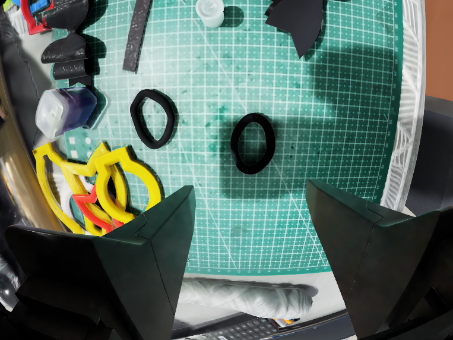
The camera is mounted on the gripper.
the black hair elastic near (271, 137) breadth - 33 mm.
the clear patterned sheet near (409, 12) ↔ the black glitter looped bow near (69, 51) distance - 279 mm.
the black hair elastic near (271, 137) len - 47 mm.
